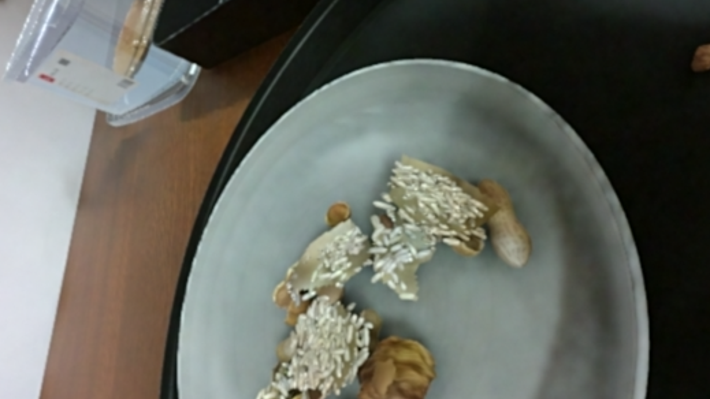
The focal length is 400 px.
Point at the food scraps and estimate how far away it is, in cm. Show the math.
Position in the image: (342, 334)
Edges: (318, 388), (339, 300)
Apparent size = √((339 − 318)² + (388 − 300)²) = 90 px
Actual size ≈ 3.0 cm
Depth = focal length × actual size ÷ apparent size = 400 × 3.0 ÷ 90 = 13.3 cm
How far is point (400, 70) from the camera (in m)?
0.153
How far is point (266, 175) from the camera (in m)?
0.207
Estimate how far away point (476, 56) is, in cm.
15.7
